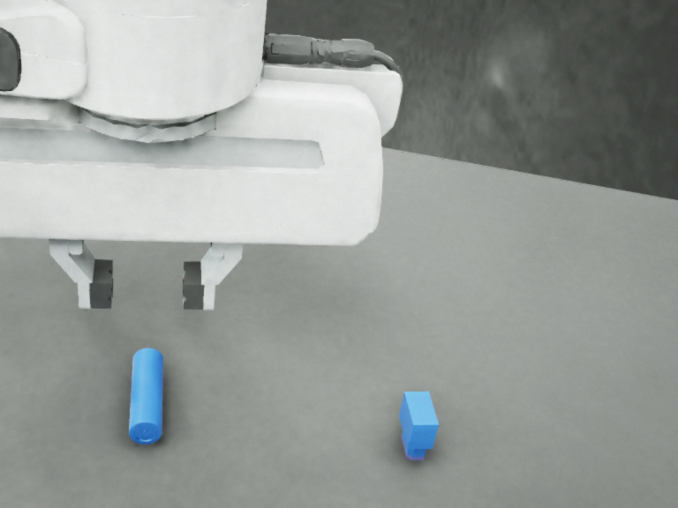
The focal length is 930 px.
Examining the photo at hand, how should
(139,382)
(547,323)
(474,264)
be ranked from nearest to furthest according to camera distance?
(139,382)
(547,323)
(474,264)

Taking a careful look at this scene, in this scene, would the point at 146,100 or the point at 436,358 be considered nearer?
the point at 146,100

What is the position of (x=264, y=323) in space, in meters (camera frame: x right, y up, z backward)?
(-0.041, -0.038, -0.510)

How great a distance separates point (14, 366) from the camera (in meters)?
0.46

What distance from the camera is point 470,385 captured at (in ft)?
1.61

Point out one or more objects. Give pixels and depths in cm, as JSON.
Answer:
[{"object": "thin blue cylinder", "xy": [146, 431], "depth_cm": 42.3}]

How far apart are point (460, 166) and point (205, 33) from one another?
375mm

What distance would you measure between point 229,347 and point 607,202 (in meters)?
0.31

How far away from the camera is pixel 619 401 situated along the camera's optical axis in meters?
0.49

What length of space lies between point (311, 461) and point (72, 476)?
4.24 inches

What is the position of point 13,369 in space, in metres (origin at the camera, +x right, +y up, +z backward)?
(-0.161, -0.058, -0.459)

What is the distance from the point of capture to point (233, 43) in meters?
0.33

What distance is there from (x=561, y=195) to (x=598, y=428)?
0.22 meters

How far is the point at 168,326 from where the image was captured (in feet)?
1.63

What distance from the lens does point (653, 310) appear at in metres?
0.56

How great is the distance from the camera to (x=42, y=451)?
1.381ft

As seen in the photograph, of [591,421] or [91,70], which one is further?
[591,421]

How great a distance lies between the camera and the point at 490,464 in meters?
0.45
